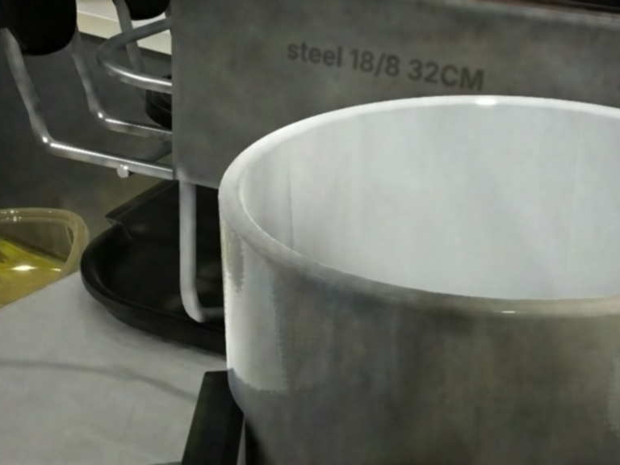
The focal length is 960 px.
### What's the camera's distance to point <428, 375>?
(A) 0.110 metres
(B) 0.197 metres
(A) 0.110 metres

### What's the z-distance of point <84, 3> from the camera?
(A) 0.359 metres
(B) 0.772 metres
(B) 0.772 metres

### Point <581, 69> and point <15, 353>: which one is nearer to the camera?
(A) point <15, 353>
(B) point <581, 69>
(B) point <581, 69>

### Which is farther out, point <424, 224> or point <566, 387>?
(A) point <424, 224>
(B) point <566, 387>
(A) point <424, 224>

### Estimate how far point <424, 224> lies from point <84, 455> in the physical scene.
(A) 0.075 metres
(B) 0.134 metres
(B) 0.134 metres

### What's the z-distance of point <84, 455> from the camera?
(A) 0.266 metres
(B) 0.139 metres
(A) 0.266 metres

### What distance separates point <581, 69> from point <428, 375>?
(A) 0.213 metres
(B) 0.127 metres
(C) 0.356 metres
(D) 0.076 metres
(B) 0.127 metres

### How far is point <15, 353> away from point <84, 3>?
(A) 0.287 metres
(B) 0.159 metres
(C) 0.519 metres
(C) 0.519 metres

